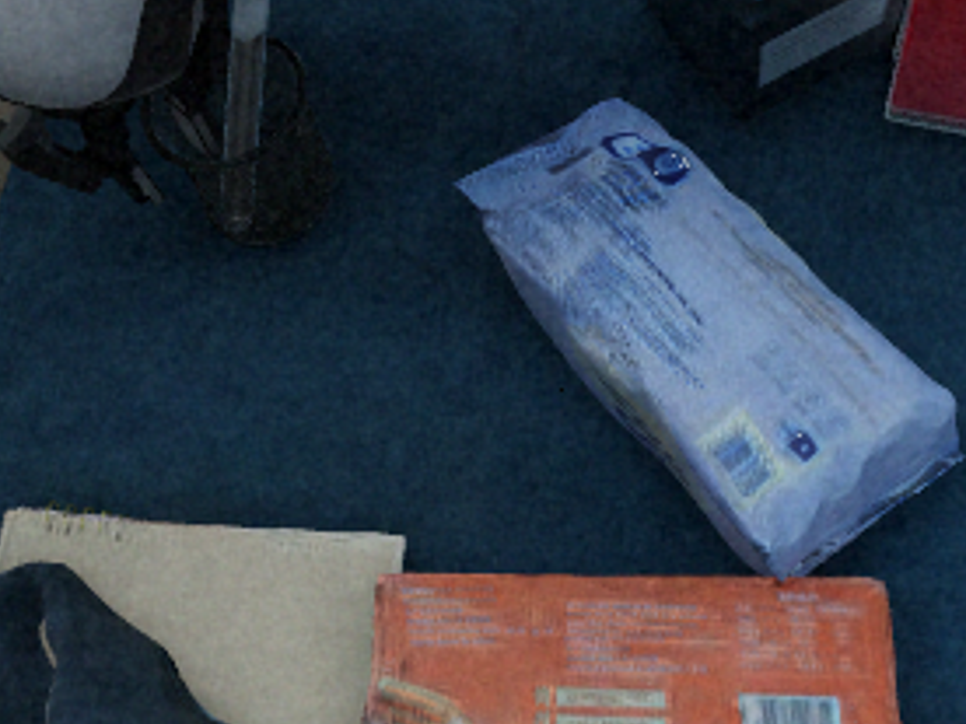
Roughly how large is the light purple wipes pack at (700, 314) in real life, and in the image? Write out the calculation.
Real span ≈ 23.9 cm
Edge pixels: (542, 139), (881, 515)
Span in pixels = sqrt((881 - 542)^2 + (515 - 139)^2) = 506 px
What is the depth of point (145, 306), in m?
0.757
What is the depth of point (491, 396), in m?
0.693
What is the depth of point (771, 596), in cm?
57.0
